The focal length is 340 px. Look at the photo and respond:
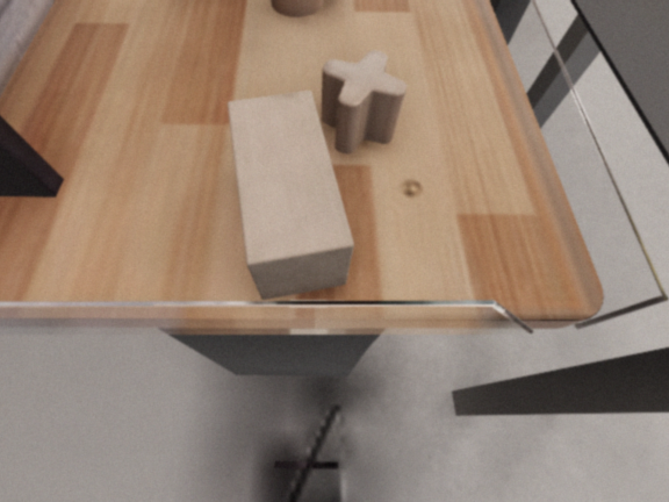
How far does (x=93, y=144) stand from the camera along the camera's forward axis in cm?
13.4

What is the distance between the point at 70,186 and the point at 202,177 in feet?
0.164

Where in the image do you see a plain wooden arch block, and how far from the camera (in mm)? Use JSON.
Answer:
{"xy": [271, 176], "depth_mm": 97}

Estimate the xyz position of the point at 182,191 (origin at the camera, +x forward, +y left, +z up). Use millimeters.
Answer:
(126, 58, 23)

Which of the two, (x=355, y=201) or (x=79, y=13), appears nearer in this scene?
(x=355, y=201)

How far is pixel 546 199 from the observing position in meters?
0.133

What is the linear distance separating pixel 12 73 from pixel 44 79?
0.64 inches

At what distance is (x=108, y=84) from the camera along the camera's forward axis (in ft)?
0.494

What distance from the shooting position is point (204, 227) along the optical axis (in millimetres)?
120

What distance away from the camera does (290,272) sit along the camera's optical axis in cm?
9.4

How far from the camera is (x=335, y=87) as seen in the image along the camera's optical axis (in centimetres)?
12.7

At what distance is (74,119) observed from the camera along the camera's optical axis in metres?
0.140

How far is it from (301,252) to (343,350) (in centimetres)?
33.3

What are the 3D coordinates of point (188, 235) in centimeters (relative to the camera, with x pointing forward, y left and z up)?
(11.8, 5.2, 0.6)

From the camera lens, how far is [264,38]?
17.0 centimetres

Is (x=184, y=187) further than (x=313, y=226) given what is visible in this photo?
Yes

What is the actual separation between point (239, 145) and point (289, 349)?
0.325m

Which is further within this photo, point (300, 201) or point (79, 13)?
point (79, 13)
